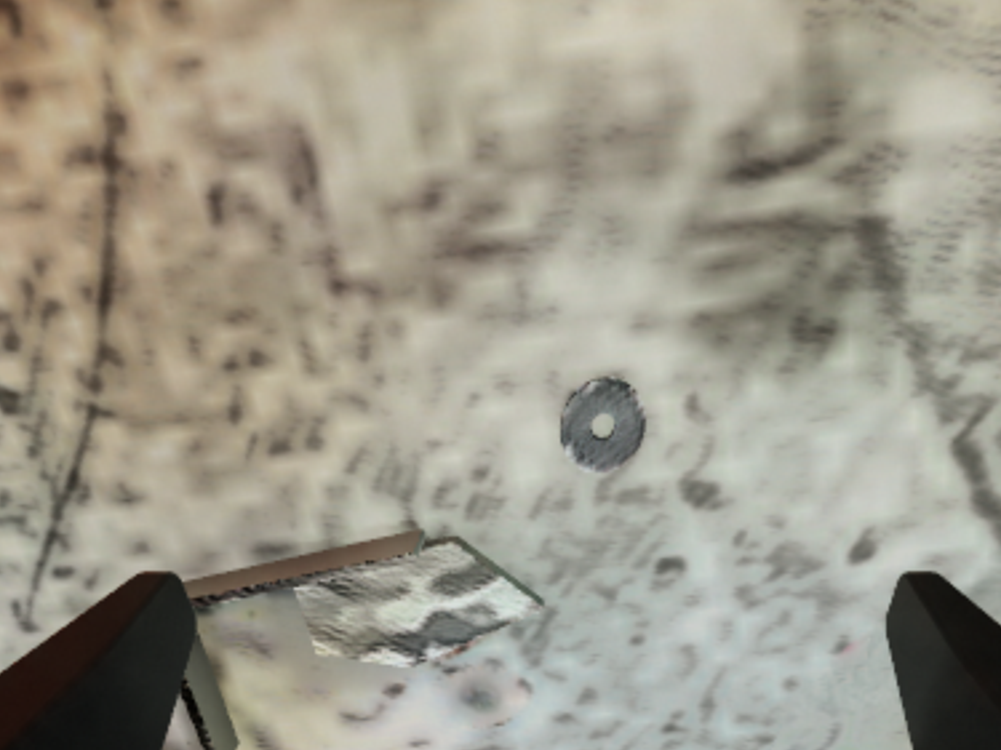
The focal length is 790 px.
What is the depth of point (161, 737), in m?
0.091
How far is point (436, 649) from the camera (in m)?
0.207
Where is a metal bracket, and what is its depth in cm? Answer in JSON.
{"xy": [452, 583], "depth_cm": 19.9}
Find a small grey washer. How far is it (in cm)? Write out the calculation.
Location: (615, 447)
Opposite edges: (603, 377), (603, 472)
Size in the image = 472 - 377 = 95 px
True size ≈ 2.4 cm
Depth = focal length × true size / size in the image = 790 × 2.4 / 95 = 20.0 cm
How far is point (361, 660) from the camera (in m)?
0.209
